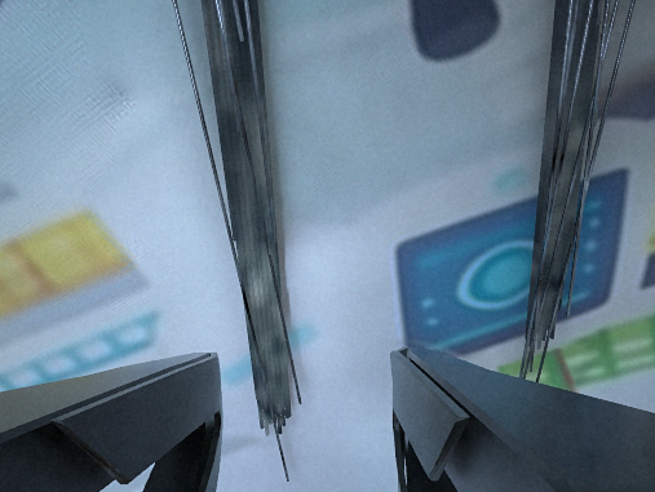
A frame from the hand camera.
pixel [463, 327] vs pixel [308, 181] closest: Pixel [308, 181].
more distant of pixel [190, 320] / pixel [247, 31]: Pixel [190, 320].
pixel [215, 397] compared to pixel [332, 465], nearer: Pixel [215, 397].
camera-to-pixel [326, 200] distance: 14.6 centimetres.
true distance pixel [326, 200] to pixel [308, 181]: 0.6 centimetres.
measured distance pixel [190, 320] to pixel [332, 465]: 7.0 centimetres.
